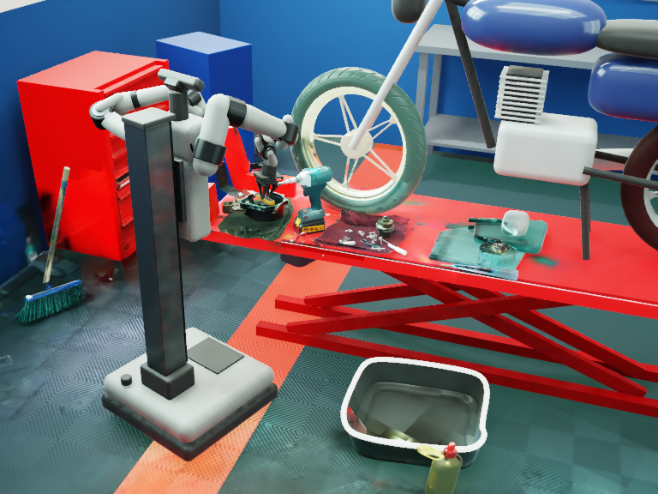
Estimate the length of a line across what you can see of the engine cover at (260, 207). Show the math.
True span ≈ 24.1 cm
Edges: (222, 207), (284, 207)
Apparent span = 284 - 222 = 62 px
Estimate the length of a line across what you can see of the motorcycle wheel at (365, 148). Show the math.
True span ≈ 58.3 cm
Edges: (310, 82), (407, 198)
Apparent span = sqrt((407 - 310)^2 + (198 - 82)^2) = 151 px
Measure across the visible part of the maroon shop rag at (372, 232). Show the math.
True span ≈ 30.5 cm
Edges: (326, 227), (405, 236)
Apparent span = sqrt((405 - 326)^2 + (236 - 227)^2) = 80 px
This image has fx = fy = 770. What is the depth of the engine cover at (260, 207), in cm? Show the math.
Depth = focal length * true span / apparent span = 770 * 24.1 / 62 = 299.3 cm
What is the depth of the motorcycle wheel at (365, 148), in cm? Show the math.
Depth = focal length * true span / apparent span = 770 * 58.3 / 151 = 297.3 cm
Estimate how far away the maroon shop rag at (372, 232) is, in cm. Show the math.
Depth = focal length * true span / apparent span = 770 * 30.5 / 80 = 293.6 cm
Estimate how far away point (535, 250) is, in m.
2.792
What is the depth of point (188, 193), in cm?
250.8
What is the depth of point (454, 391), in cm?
311.6
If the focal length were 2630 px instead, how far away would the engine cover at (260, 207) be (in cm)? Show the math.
Depth = focal length * true span / apparent span = 2630 * 24.1 / 62 = 1022.3 cm
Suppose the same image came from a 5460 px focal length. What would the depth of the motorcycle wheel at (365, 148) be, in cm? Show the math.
Depth = focal length * true span / apparent span = 5460 * 58.3 / 151 = 2108.1 cm
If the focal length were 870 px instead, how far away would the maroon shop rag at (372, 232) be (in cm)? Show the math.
Depth = focal length * true span / apparent span = 870 * 30.5 / 80 = 331.7 cm
